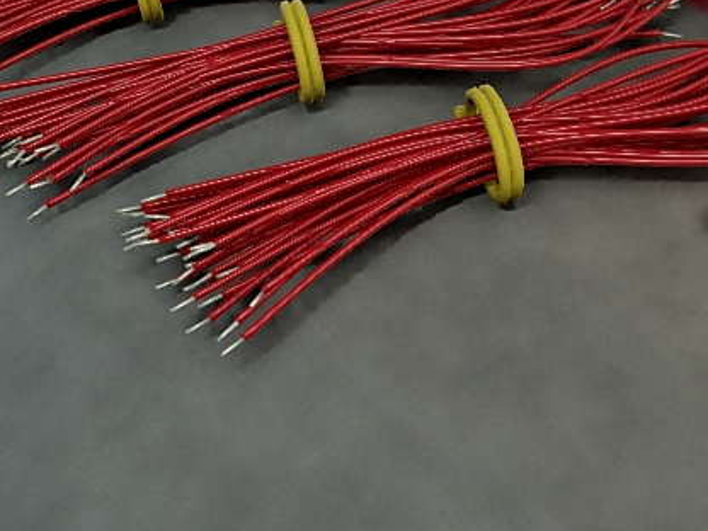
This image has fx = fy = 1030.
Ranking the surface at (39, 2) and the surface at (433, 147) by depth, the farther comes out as the surface at (39, 2).
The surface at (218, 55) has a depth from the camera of 23.3 cm.
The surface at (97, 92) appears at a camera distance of 22.9 cm.
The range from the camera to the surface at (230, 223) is 20.6 cm.
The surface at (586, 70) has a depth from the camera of 22.0 cm.
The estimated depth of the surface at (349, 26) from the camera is 23.3 cm.
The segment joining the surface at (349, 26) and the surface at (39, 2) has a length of 8.1 cm.
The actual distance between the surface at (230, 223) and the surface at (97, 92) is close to 5.0 cm.
